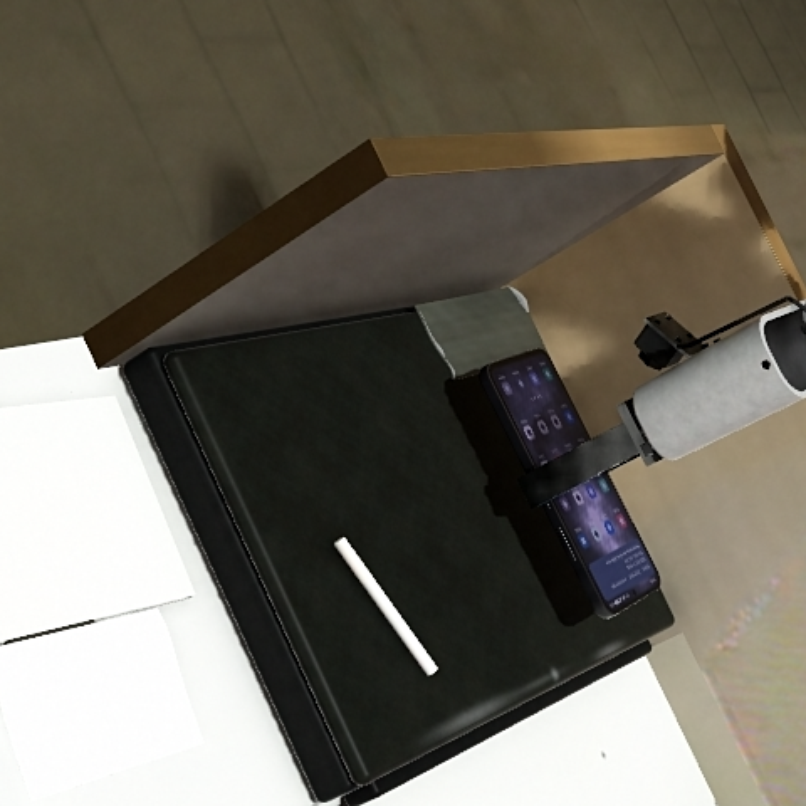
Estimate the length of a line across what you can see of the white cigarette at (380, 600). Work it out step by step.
True size: about 8.9 cm
Edge pixels: (337, 539), (433, 673)
Apparent size = sqrt((433 - 337)^2 + (673 - 539)^2) = 165 px
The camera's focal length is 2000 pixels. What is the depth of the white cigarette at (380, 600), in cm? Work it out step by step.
Distance from the camera = focal length * true size / apparent size = 2000 * 8.9 / 165 = 107.9 cm
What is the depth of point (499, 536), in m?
1.185
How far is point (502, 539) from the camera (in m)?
1.186
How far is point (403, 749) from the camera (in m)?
1.029
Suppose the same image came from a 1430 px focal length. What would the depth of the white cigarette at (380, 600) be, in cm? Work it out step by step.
Distance from the camera = focal length * true size / apparent size = 1430 * 8.9 / 165 = 77.1 cm
